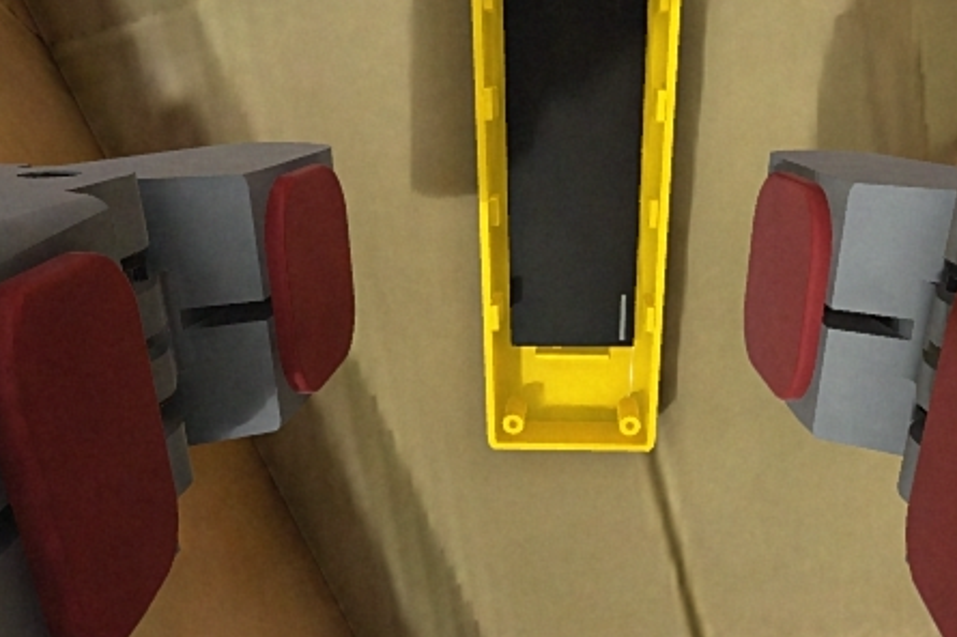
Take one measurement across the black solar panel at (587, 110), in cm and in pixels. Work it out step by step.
Actual size: about 2.9 cm
Edge pixels: (505, 110), (642, 110)
Size in the image = 642 - 505 = 137 px
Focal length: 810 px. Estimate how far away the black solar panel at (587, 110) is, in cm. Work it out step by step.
Distance from the camera = focal length * actual size / size in the image = 810 * 2.9 / 137 = 17.1 cm
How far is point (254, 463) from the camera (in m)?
0.21
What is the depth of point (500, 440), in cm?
19.5
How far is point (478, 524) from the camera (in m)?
0.22
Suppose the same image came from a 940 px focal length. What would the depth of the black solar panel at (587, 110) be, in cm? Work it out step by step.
Distance from the camera = focal length * actual size / size in the image = 940 * 2.9 / 137 = 19.9 cm
